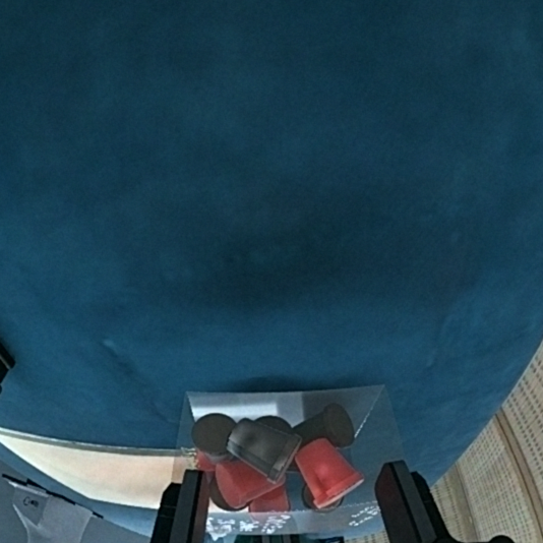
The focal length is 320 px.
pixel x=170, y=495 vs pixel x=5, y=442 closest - Pixel x=170, y=495
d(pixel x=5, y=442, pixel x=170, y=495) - 14 in
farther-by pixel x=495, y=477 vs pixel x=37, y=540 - 8 in
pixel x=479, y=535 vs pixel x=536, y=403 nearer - Pixel x=536, y=403
